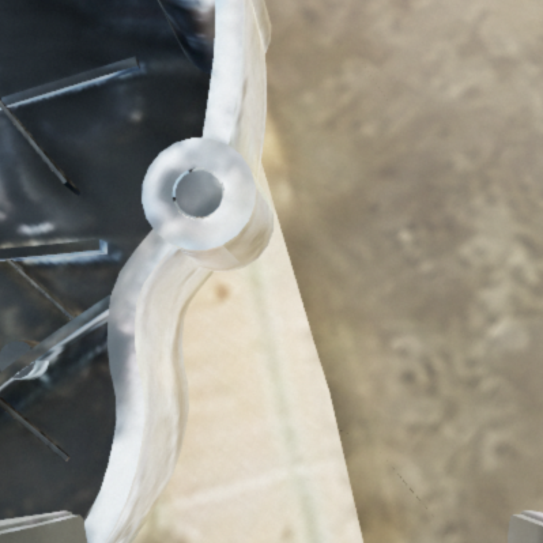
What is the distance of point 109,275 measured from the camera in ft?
0.86

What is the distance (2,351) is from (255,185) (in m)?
0.09

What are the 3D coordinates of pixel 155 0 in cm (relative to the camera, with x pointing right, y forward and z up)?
(-3.0, 26.9, 7.0)

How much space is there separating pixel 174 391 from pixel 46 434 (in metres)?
0.04

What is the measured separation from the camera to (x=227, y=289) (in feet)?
1.02

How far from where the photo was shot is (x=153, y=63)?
0.27 m

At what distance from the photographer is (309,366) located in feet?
0.97

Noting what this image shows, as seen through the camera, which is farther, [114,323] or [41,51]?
[41,51]

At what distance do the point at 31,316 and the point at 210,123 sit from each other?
8.8cm

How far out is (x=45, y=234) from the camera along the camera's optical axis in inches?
10.43

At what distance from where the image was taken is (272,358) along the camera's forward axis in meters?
0.30

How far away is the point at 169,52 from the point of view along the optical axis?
0.876 feet

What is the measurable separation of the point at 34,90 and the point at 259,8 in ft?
0.22

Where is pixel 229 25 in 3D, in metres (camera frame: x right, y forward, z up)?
(-0.008, 0.201, 0.048)

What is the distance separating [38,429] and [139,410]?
0.07 meters

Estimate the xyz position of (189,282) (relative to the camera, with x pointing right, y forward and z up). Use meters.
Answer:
(-0.018, 0.238, -0.002)

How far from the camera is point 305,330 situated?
302 mm

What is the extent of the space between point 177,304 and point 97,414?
0.04m

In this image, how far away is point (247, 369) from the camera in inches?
11.75
